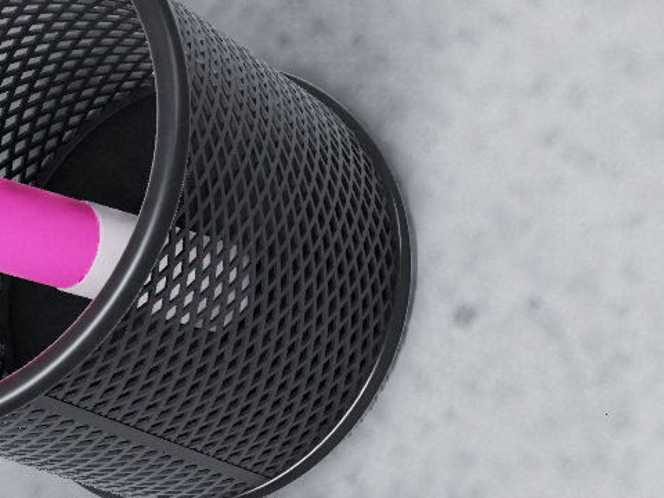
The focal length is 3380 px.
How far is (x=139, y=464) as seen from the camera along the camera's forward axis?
57.1 centimetres

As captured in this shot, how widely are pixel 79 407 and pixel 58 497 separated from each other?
0.090 m

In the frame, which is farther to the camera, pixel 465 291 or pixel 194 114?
pixel 465 291

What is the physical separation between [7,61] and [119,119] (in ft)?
0.115

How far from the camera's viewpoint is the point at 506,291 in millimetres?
593

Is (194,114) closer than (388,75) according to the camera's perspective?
Yes

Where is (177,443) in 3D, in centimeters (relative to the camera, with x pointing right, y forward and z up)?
(-2.6, 56.6, -3.3)

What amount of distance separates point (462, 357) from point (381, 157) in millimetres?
40

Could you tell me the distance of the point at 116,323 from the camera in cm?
51.1

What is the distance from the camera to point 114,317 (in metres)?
0.510

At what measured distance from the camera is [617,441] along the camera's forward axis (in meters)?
0.578

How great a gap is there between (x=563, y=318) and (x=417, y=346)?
0.091 feet

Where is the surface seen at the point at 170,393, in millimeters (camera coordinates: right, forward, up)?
(-26, 548, -23)

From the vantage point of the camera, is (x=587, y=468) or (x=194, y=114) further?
(x=587, y=468)

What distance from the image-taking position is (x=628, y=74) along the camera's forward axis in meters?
0.594

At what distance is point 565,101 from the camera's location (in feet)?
1.960

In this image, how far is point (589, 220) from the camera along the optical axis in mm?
590

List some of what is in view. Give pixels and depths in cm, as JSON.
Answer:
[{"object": "black mesh bin", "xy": [64, 370], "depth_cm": 51.1}]
